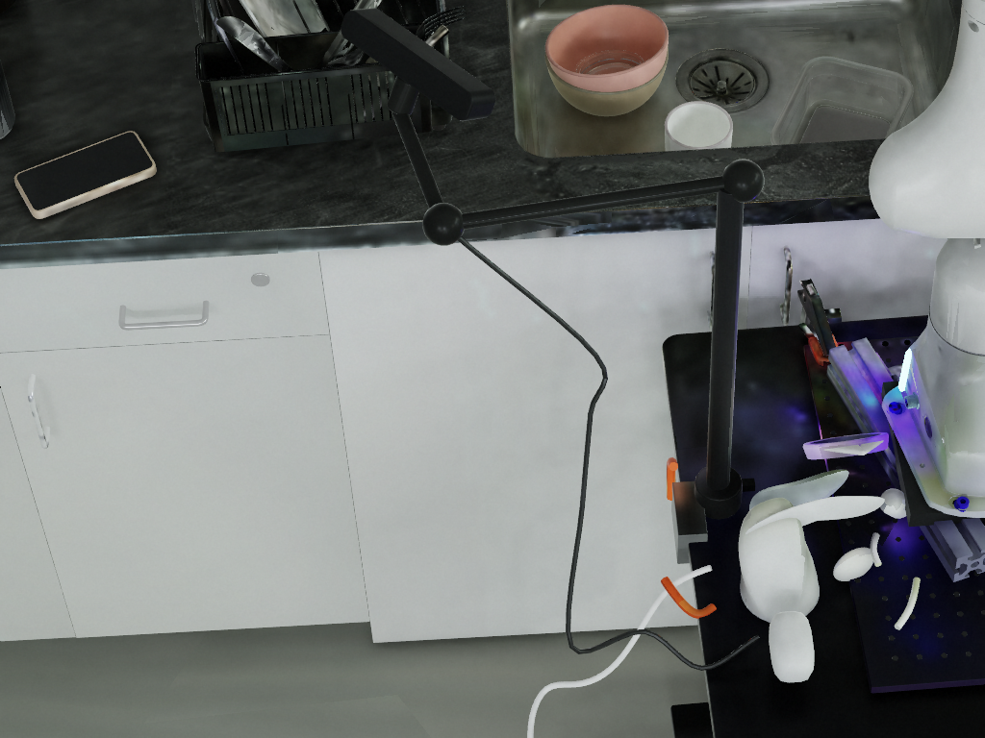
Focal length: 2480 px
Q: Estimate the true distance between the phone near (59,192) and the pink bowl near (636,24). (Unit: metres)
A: 0.75
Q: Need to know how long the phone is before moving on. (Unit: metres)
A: 0.15
